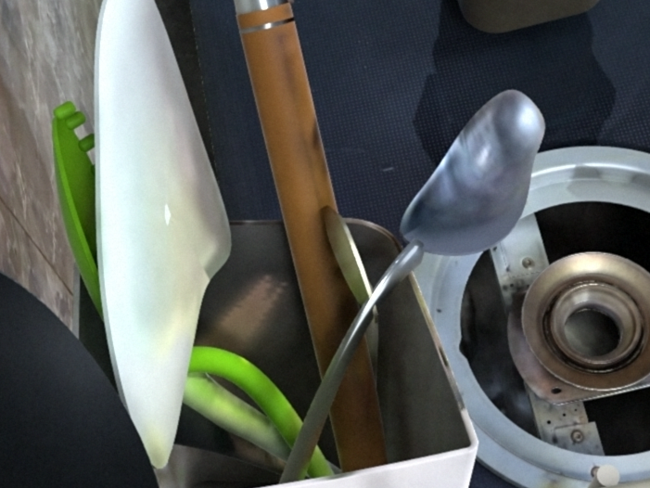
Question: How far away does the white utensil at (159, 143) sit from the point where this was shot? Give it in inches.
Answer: 11.5

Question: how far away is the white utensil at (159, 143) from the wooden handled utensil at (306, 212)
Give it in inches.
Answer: 1.8

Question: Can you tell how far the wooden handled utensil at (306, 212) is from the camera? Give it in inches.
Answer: 12.2

